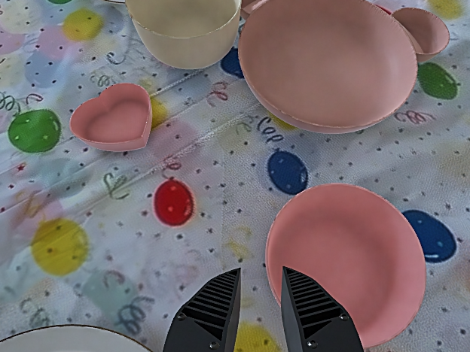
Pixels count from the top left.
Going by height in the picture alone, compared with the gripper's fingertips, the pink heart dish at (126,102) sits higher.
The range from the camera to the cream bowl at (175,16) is 36 cm.
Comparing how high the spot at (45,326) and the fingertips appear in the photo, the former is lower.
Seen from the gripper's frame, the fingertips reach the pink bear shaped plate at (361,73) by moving 11 cm right, 12 cm up and 21 cm forward.
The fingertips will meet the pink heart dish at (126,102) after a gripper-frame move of 13 cm left, 9 cm up and 17 cm forward.
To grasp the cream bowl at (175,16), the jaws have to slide left.
